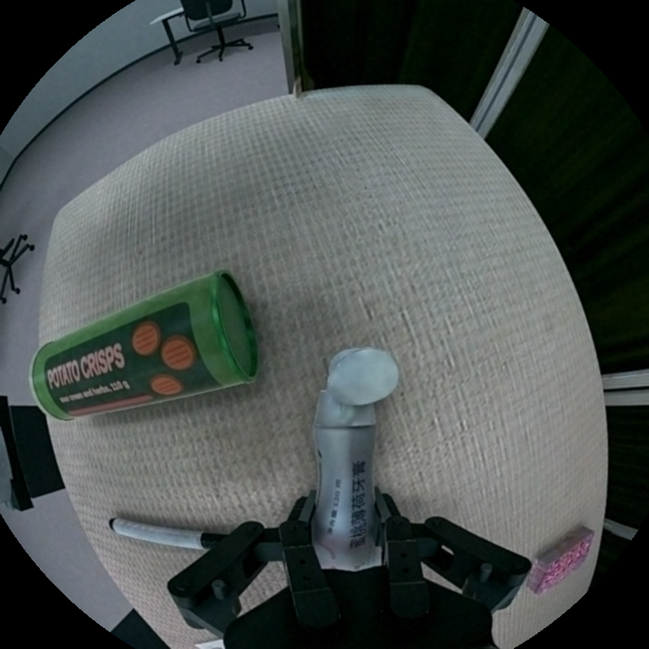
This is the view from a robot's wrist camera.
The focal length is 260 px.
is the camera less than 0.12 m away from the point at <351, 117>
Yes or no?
no
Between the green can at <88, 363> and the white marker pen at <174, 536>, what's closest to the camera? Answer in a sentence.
The closer one is the green can.
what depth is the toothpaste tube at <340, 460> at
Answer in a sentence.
I'd estimate 0.112 m.
